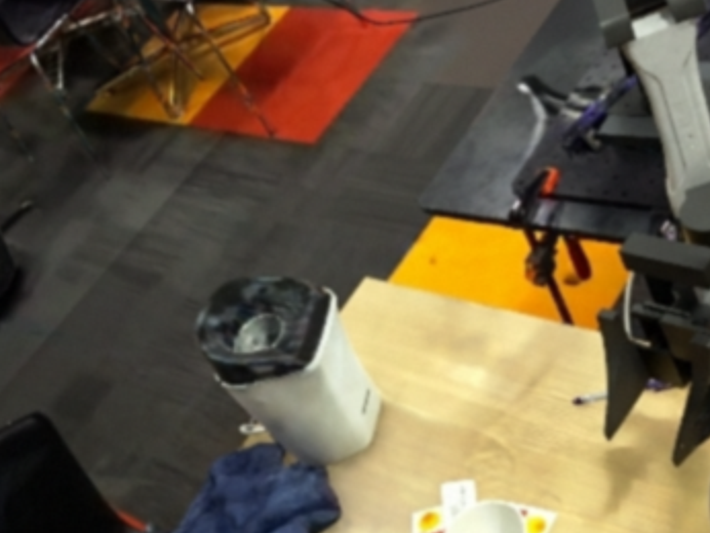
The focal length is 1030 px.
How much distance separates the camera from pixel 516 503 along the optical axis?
1112mm

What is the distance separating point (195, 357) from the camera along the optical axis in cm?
274.2

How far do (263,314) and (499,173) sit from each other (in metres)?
0.40

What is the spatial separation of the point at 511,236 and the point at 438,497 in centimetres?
142.6

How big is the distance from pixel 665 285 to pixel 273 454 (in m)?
0.57

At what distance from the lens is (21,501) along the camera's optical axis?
155.8cm

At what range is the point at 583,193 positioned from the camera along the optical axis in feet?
4.22

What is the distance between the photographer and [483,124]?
1.50 m

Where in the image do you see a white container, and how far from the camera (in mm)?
(325, 396), 1177 mm

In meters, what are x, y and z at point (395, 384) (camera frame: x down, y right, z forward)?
(0.152, 0.052, 1.319)

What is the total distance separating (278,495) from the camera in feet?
4.03

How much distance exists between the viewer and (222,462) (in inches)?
52.72

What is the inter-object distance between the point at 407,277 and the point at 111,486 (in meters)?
0.89

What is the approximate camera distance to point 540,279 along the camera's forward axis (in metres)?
1.34

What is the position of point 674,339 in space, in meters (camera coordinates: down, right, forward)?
(0.064, 0.283, 0.897)
